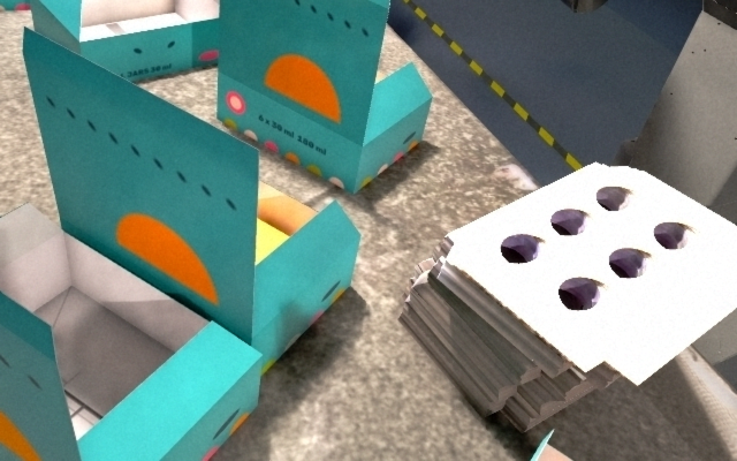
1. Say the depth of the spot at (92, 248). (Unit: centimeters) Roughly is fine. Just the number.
54
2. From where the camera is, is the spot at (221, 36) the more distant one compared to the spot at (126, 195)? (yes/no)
Yes
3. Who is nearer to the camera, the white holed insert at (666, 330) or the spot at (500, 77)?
white holed insert at (666, 330)
